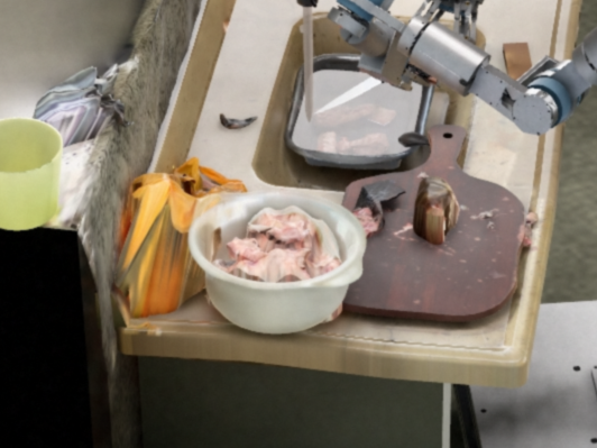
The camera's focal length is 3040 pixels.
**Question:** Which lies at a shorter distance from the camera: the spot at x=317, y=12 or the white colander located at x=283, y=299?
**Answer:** the white colander located at x=283, y=299

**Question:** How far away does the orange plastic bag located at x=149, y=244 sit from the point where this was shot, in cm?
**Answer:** roughly 442 cm

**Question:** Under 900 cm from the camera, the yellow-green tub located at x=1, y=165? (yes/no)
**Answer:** yes

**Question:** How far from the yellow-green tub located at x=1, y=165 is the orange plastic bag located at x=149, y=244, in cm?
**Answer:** roughly 27 cm

